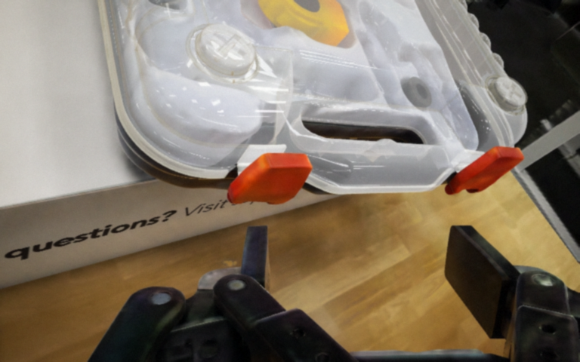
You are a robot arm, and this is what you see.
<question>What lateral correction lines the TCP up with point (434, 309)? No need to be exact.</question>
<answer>right: 13 cm</answer>
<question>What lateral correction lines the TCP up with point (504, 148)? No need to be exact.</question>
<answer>right: 12 cm</answer>
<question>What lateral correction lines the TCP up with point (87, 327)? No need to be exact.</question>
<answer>left: 15 cm</answer>
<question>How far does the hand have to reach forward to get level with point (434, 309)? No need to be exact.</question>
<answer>23 cm</answer>
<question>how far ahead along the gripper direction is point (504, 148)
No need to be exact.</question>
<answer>12 cm</answer>
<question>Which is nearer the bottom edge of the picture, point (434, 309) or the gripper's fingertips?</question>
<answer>point (434, 309)</answer>
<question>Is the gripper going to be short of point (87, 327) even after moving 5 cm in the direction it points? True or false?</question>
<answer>true</answer>
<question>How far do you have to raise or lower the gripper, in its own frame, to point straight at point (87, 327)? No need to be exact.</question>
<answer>down: 11 cm</answer>
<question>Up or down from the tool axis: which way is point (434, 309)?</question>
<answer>down</answer>
